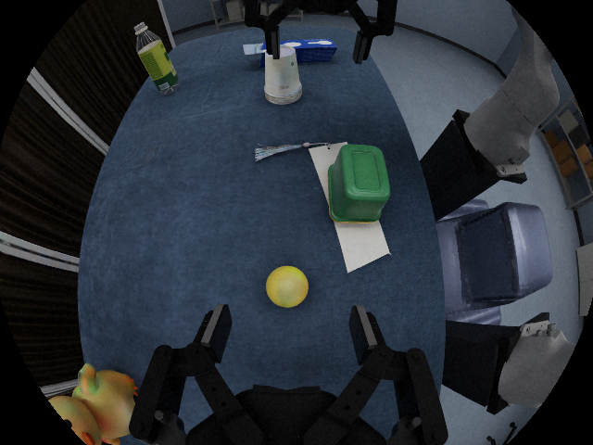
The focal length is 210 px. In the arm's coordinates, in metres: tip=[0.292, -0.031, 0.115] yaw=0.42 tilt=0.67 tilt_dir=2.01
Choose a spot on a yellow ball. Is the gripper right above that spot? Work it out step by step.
Yellow ball: at (285, 278)
Where the gripper would land: (293, 302)
Gap right in the picture: about -0.008 m
Gap up in the picture: about 0.027 m
Picture right, in the arm's axes = (cos(yaw), sin(yaw)) = (cos(0.42), sin(0.42)) = (0.913, 0.408)
Picture up, in the arm's axes = (-sin(yaw), cos(yaw)) = (-0.408, 0.913)
Move = gap right * picture right + gap up * picture up = -0.008 * (0.913, 0.408) + 0.027 * (-0.408, 0.913) = (-0.018, 0.021) m
Target = tip + move = (0.292, -0.031) + (-0.018, 0.021) = (0.274, -0.010) m
Length of the move = sqrt((-0.018)^2 + 0.021^2) = 0.028 m
Lined up (within 0.02 m)? 0.028 >= 0.02, so no
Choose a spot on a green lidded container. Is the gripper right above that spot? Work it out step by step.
Green lidded container: at (362, 180)
Where the gripper would land: (293, 302)
Gap right in the picture: about 0.079 m
Gap up in the picture: about 0.131 m
Picture right, in the arm's axes = (cos(yaw), sin(yaw)) = (cos(0.42), sin(0.42)) = (0.913, 0.408)
Picture up, in the arm's axes = (-sin(yaw), cos(yaw)) = (-0.408, 0.913)
Move = gap right * picture right + gap up * picture up = 0.079 * (0.913, 0.408) + 0.131 * (-0.408, 0.913) = (0.019, 0.152) m
Target = tip + move = (0.292, -0.031) + (0.019, 0.152) = (0.311, 0.121) m
Length of the move = sqrt(0.019^2 + 0.152^2) = 0.153 m
Lined up (within 0.02 m)? 0.153 >= 0.02, so no
